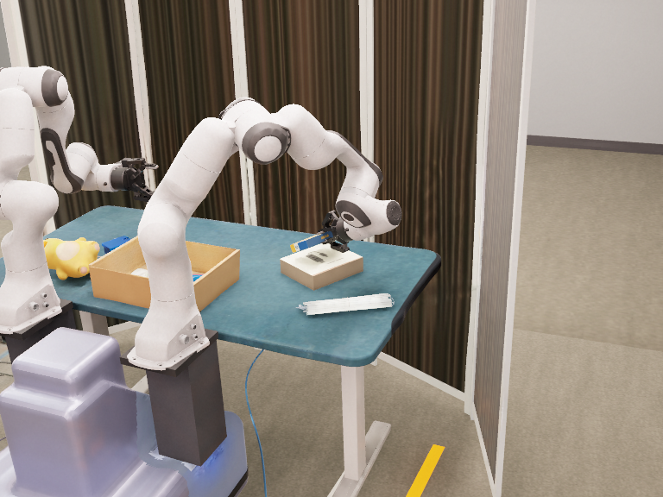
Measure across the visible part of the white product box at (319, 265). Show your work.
Real span ≈ 22.1 cm
Opposite edges: (289, 277), (354, 253)
Apparent span = sqrt((354 - 289)^2 + (277 - 253)^2) = 69 px
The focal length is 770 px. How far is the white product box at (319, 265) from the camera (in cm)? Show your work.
Depth = focal length * real span / apparent span = 770 * 22.1 / 69 = 246.6 cm
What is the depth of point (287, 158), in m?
3.02
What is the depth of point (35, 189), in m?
2.07
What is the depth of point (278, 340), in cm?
206.8
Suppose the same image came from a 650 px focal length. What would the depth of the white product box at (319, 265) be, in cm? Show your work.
Depth = focal length * real span / apparent span = 650 * 22.1 / 69 = 208.2 cm
